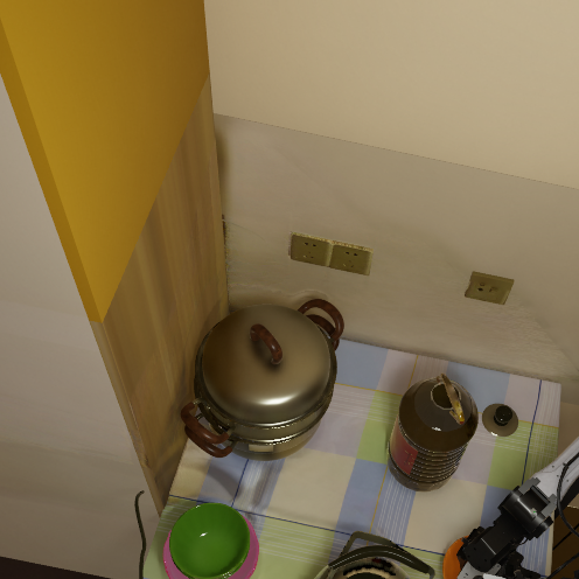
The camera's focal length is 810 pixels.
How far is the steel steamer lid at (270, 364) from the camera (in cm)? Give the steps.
Physical span ≈ 25.6 cm
Edges: (199, 364), (332, 364)
Apparent span = 332 − 199 = 133 px
Distance = focal length × physical span ÷ apparent span = 810 × 25.6 ÷ 133 = 155.9 cm
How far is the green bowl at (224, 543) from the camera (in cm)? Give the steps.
Physical span ≈ 14.9 cm
Edges: (169, 541), (249, 541)
Apparent span = 249 − 169 = 80 px
Distance = focal length × physical span ÷ apparent span = 810 × 14.9 ÷ 80 = 150.9 cm
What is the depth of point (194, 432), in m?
1.536
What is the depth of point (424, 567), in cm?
146.9
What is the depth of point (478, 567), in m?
1.419
